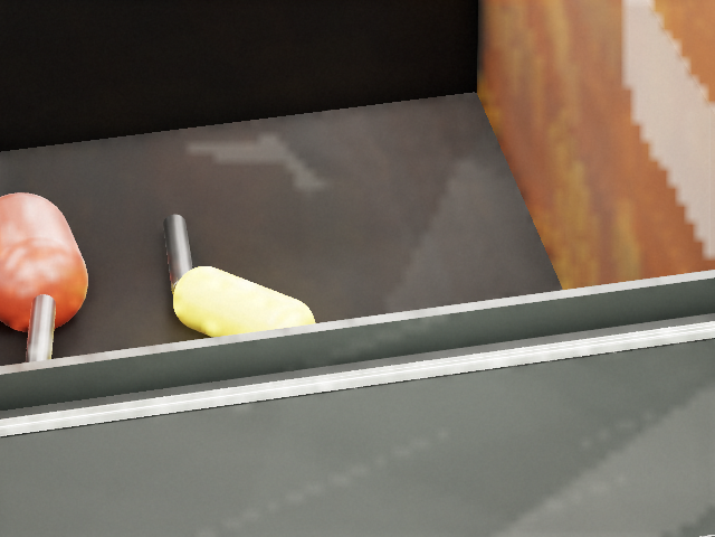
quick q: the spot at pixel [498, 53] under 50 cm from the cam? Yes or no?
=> no
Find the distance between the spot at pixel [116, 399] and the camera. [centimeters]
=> 34.9
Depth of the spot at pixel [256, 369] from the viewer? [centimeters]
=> 35.2
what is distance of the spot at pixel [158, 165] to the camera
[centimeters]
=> 69.6
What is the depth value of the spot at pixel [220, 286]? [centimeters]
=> 61.2
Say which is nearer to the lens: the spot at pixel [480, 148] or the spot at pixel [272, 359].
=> spot at pixel [272, 359]
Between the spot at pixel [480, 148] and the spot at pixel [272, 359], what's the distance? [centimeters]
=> 34.9
